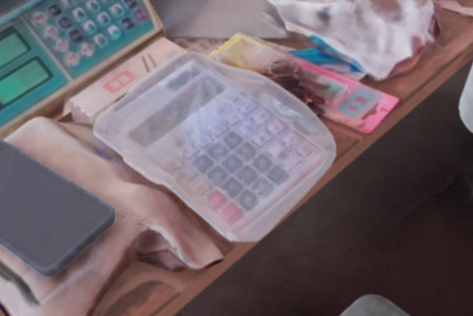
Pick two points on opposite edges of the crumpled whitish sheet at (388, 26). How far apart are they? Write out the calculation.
Real span ≈ 13.8 cm
Edge pixels: (295, 37), (441, 21)
Span in pixels = √((441 - 295)² + (37 - 21)²) = 147 px
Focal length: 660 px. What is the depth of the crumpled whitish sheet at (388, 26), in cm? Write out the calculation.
Distance = focal length · real span / span in pixels = 660 · 13.8 / 147 = 62.0 cm
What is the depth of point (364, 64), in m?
0.637
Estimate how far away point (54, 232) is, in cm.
47.9
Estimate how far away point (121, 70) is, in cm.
65.0
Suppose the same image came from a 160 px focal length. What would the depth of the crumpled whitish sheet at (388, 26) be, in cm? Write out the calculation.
Distance = focal length · real span / span in pixels = 160 · 13.8 / 147 = 15.0 cm
